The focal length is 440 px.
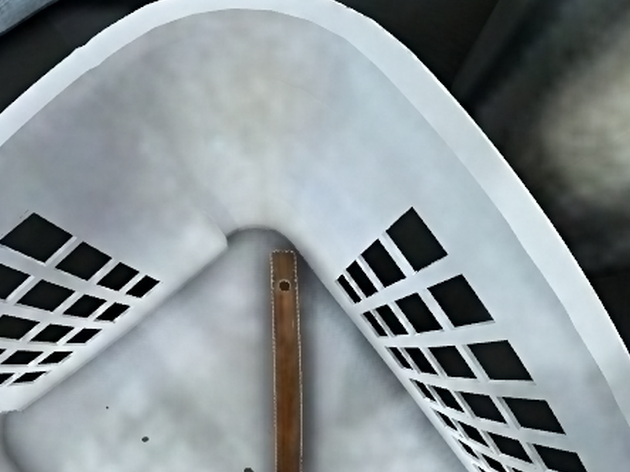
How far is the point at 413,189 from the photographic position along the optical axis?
0.069m

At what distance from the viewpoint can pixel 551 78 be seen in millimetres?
101

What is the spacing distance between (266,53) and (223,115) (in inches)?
0.90

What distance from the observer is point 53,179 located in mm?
67

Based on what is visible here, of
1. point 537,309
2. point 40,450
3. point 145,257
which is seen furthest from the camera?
point 40,450

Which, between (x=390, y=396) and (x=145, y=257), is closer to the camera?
(x=145, y=257)

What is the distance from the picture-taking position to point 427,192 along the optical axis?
0.215 feet

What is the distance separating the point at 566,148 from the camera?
4.23 inches

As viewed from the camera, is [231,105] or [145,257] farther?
[145,257]

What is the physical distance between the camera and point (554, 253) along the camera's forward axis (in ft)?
0.177

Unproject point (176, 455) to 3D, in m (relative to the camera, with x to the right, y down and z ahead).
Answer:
(-0.052, 0.086, 0.149)

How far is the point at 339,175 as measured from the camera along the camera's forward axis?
0.089 m

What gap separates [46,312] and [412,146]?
97mm

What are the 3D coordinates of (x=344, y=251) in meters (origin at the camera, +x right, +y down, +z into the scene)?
(0.008, 0.004, 0.115)

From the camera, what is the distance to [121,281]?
0.162 m

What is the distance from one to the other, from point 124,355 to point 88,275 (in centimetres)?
3.6

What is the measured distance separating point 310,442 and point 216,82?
133 mm
